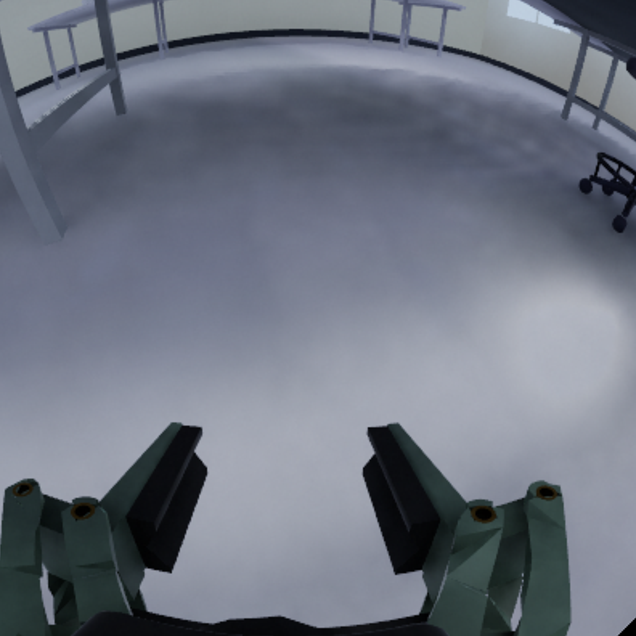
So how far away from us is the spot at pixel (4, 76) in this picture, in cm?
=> 19.3 cm
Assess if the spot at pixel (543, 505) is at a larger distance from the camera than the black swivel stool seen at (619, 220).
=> No
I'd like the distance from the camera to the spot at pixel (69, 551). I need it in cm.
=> 3.7 cm
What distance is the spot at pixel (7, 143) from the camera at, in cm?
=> 25.6 cm
